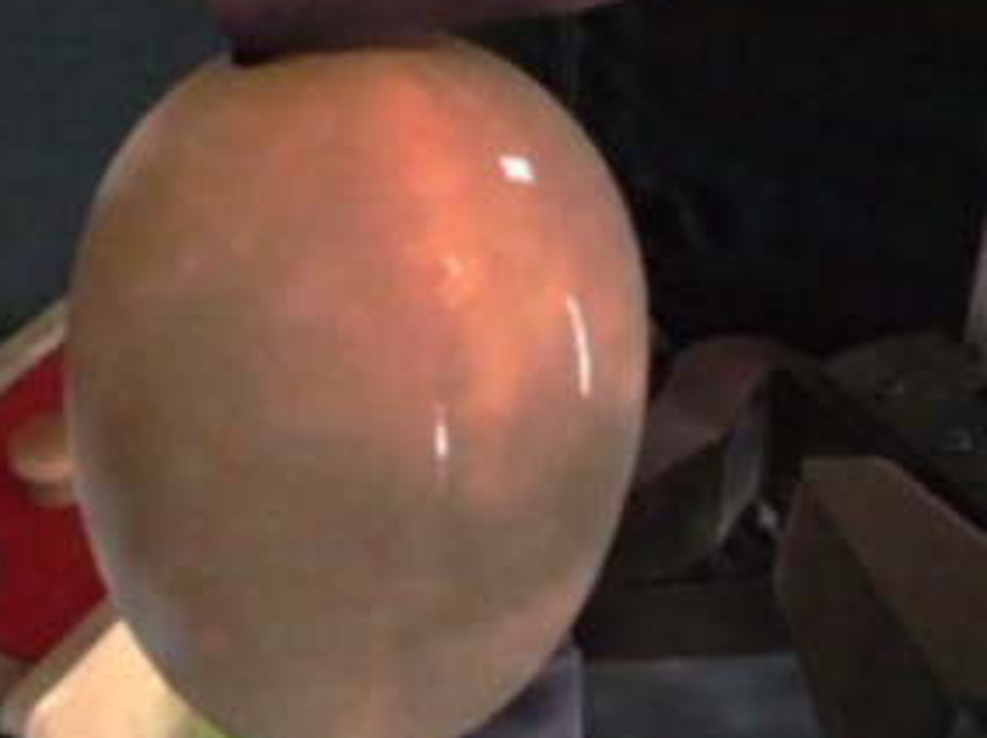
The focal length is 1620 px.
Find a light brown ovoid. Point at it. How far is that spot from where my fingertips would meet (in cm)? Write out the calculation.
Where the fingertips would meet: pixel (359, 591), depth ≈ 11.1 cm
Light brown ovoid: pixel (320, 369), depth ≈ 9.8 cm
Ahead = object depth - fingertip depth = 9.8 - 11.1 = -1.3 cm
Right of the fingertips ≈ -0.2 cm
Down from the fingertips ≈ -1.6 cm
Distance = sqrt(ahead^2 + right^2 + down^2) = sqrt((-1.3)^2 + (-0.2)^2 + (-1.6)^2) = 2.1 cm
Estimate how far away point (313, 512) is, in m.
0.10
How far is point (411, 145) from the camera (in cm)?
10.1
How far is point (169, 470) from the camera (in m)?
0.10
